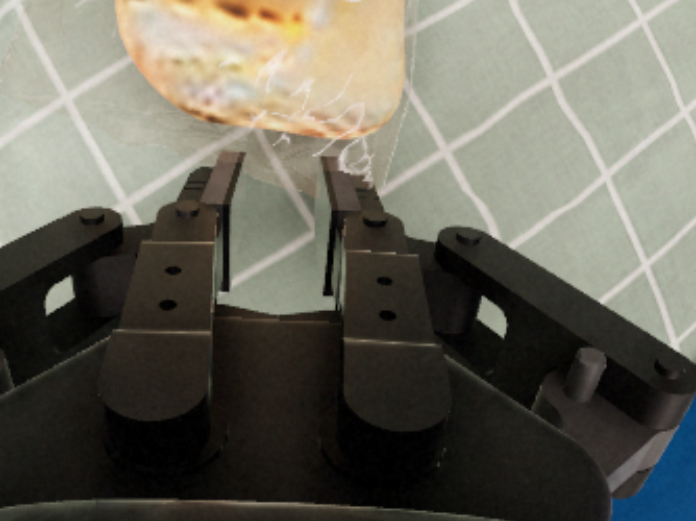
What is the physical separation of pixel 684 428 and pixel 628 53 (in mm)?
153

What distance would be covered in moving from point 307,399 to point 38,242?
0.058 metres

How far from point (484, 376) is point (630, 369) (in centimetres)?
3.3

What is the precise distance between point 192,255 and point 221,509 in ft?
0.208

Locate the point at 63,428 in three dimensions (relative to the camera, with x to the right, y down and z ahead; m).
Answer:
(-0.033, 0.021, 0.060)

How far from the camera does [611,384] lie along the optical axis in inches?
3.23

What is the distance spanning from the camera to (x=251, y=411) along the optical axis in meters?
0.068

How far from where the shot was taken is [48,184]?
16.2cm

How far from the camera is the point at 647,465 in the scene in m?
0.082

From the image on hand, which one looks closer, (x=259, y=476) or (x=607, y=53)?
(x=259, y=476)

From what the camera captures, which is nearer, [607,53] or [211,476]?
[211,476]

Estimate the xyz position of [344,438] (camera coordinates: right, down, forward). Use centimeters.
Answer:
(0.0, 2.0, 6.2)

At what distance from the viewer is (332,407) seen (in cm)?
6.9

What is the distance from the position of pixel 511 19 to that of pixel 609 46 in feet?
0.133

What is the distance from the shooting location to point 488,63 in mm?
176

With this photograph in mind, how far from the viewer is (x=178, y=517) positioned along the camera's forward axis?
0.027m

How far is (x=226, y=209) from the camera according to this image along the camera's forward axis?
11.9 centimetres

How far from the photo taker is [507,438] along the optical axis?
0.068m

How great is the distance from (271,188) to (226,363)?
104 millimetres

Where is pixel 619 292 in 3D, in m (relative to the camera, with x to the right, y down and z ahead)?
(0.100, 0.015, 0.197)
